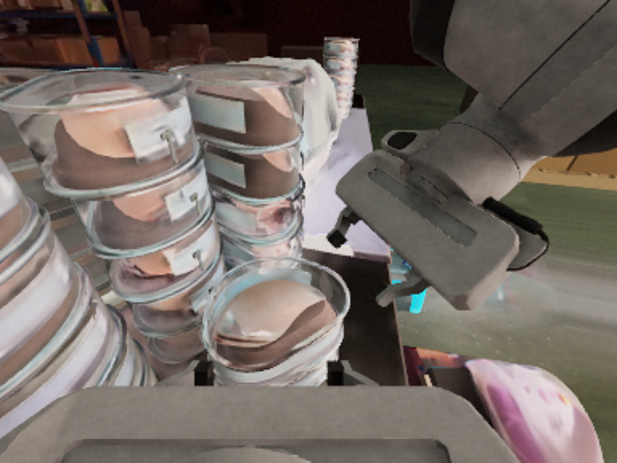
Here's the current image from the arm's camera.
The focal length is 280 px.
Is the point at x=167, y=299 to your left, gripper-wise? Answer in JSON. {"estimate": true}
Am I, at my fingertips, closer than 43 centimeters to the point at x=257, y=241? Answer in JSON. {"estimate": true}
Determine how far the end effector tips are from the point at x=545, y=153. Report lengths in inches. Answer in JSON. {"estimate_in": 10.8}
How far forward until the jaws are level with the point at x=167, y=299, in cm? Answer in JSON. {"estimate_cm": 10.2}
